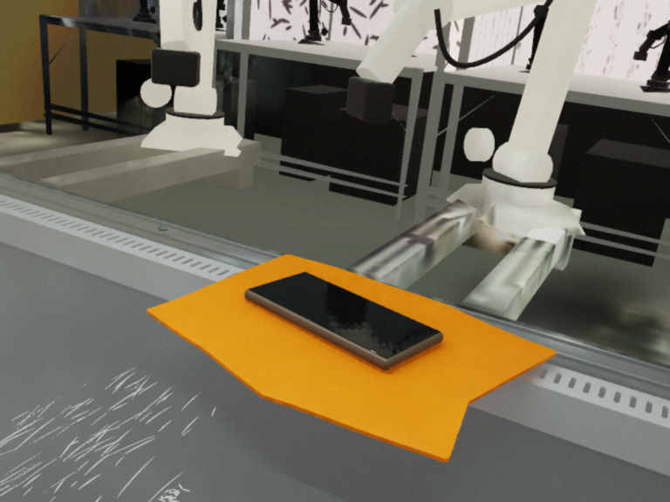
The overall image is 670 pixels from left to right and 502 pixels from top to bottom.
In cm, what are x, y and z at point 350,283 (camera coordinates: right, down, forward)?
(1.4, 3.0, 62.8)

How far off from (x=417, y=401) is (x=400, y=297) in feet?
0.544

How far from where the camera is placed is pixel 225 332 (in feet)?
1.701

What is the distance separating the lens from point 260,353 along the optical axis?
0.494m

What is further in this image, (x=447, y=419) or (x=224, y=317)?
(x=224, y=317)

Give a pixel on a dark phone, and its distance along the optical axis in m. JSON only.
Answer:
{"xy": [335, 318], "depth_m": 0.538}

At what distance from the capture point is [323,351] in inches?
19.99

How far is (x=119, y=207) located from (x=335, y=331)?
0.405 meters

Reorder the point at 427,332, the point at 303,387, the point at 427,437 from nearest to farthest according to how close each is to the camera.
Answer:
1. the point at 427,437
2. the point at 303,387
3. the point at 427,332

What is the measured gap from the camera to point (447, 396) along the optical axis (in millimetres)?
460

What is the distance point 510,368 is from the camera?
0.504 meters

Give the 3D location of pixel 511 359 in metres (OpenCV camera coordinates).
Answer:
(0.136, 0.083, 0.521)

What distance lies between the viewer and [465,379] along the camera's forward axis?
485 mm

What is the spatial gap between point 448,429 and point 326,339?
134 millimetres

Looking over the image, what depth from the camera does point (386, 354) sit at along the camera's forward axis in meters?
0.491

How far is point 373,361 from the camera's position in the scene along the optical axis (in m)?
0.489

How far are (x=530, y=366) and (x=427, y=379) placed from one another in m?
0.085

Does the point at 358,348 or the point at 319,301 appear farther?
the point at 319,301
